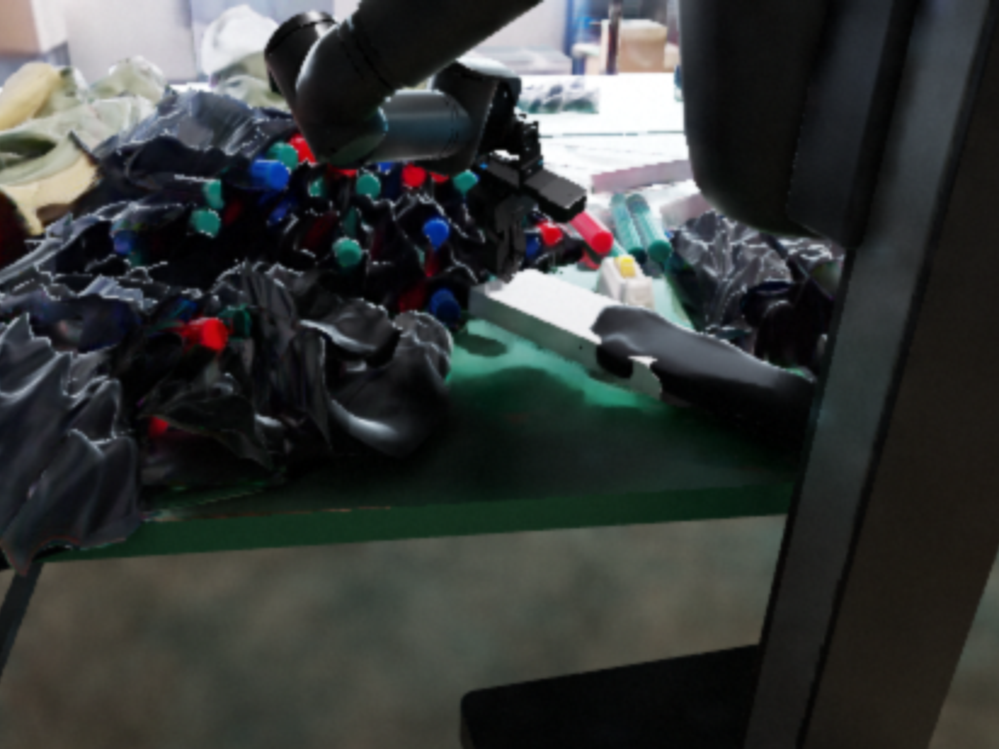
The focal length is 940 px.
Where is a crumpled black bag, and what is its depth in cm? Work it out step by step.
Pixel: (352, 340)
Edges: (234, 269), (397, 347)
Span in pixels = sqrt((397 - 234)^2 + (347 - 269)^2) = 181 px
Actual span ≈ 22.1 cm
Distance = focal length * actual span / span in pixels = 940 * 22.1 / 181 = 114.8 cm
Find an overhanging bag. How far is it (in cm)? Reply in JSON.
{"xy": [88, 486], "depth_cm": 87.6}
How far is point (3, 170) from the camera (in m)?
1.545
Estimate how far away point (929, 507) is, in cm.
75.8
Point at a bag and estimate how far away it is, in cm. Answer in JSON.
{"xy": [697, 250], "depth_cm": 136.5}
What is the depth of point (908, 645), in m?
0.832
